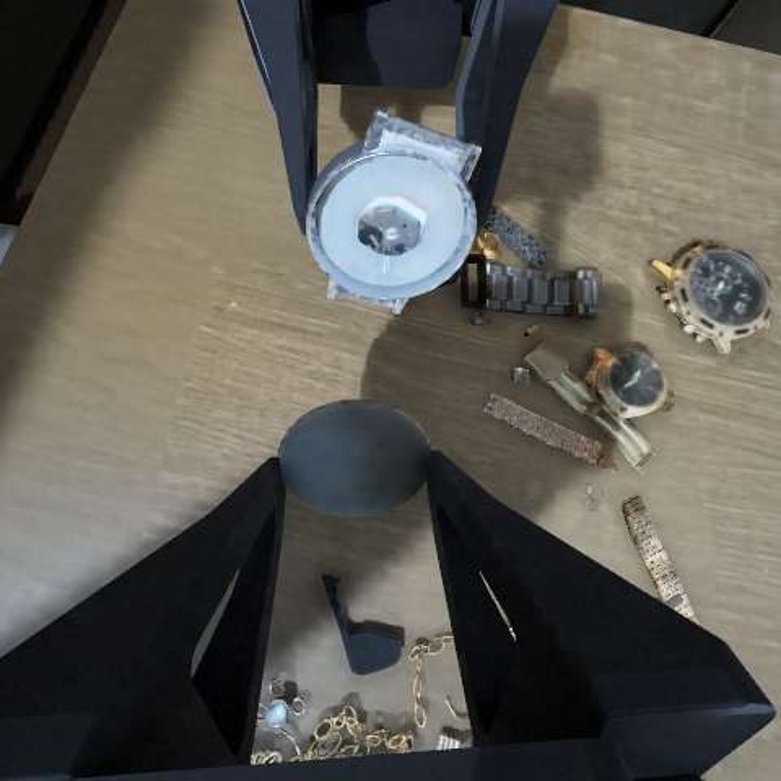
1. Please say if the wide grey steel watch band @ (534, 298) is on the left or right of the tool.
I'd say right.
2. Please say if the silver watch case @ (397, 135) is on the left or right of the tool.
I'd say right.
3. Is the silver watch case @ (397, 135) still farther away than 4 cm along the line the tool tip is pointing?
No
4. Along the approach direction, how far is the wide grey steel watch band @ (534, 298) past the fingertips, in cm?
9.1 cm or so.
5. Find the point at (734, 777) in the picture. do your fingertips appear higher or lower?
The fingertips are higher in the picture.
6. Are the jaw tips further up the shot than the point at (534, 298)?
No.
